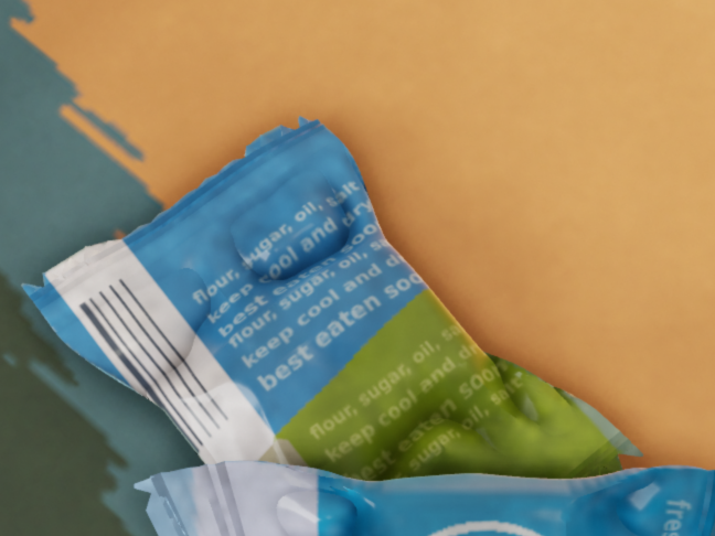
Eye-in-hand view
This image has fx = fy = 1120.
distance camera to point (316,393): 12 centimetres
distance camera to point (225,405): 12 centimetres
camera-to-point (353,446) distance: 12 centimetres
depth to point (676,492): 11 centimetres
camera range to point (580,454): 12 centimetres
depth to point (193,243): 13 centimetres
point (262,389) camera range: 12 centimetres
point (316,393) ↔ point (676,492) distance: 4 centimetres
